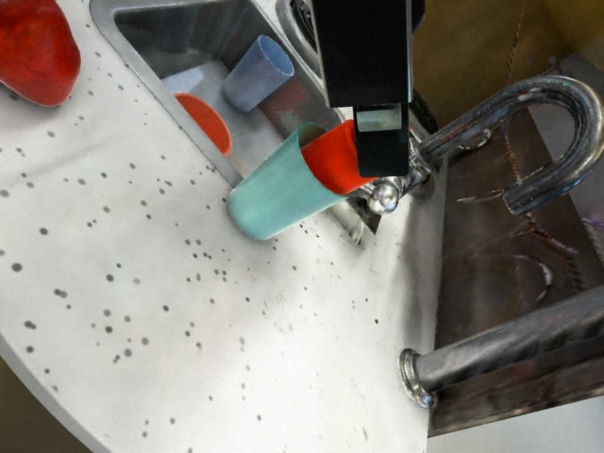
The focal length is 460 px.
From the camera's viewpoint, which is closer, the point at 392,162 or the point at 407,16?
the point at 407,16

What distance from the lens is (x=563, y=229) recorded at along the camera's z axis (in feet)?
1.341

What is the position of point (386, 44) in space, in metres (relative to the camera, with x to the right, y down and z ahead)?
(0.028, -0.060, 0.151)

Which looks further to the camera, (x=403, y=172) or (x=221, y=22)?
(x=221, y=22)

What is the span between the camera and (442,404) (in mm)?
336

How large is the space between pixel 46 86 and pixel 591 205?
1.243ft

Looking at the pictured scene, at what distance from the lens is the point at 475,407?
1.027 feet

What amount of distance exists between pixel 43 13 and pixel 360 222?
0.830 feet

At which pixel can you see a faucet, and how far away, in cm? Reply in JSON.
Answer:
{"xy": [482, 118], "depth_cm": 33.9}

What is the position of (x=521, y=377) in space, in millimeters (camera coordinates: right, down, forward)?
(147, 101, 307)

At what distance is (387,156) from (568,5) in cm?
45.0

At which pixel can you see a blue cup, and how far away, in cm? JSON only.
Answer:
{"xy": [272, 72], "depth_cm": 43.8}

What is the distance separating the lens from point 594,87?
548mm

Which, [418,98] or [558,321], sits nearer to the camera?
[558,321]

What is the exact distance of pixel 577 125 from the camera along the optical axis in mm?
286

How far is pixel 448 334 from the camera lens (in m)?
0.398

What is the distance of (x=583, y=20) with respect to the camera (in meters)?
0.480

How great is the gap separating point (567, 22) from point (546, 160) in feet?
0.640

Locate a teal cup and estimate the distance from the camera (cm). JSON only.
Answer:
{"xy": [278, 196], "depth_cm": 24.9}

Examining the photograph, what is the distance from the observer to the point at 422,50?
777 mm
